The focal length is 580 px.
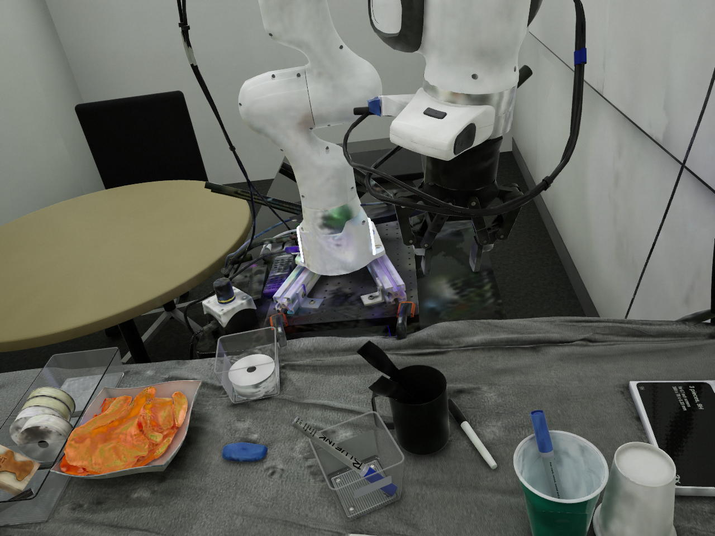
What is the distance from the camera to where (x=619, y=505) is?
0.64m

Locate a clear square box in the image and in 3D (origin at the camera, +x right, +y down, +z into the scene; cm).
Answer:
(233, 379), at (-20.0, 18.1, 93.7)

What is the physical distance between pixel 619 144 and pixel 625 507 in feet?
4.32

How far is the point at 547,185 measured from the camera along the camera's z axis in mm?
551

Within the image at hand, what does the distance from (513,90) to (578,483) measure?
0.46 m

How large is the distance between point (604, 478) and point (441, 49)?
0.47 meters

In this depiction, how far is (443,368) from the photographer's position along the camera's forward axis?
0.98 meters

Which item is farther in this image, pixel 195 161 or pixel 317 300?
pixel 195 161

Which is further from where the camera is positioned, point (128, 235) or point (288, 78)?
point (128, 235)

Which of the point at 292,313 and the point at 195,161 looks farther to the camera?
the point at 195,161

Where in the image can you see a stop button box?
[230,314]

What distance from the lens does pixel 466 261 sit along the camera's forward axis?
1277 millimetres

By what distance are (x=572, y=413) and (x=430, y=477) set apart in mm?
238

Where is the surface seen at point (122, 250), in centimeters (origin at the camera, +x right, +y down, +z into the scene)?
(-64.3, -4.8, 158.4)

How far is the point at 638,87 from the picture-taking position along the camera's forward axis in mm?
1493

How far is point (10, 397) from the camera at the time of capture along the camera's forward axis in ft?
3.53

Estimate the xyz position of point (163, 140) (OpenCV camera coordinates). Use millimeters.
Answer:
(-767, -503, 2296)

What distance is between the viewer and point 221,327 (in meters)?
1.14

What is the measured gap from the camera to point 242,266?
1.40 m
